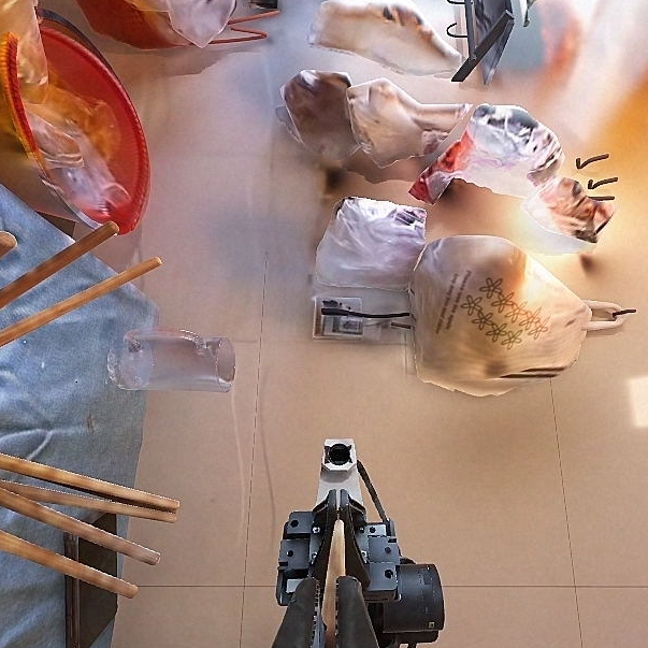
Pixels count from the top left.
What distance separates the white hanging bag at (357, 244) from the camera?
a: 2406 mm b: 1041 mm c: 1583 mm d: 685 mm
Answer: d: 685 mm
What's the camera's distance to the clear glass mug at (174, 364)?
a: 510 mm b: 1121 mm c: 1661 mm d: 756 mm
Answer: a: 510 mm
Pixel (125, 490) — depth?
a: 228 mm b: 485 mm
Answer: a: 228 mm
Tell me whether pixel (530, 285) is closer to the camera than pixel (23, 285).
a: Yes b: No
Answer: b: No
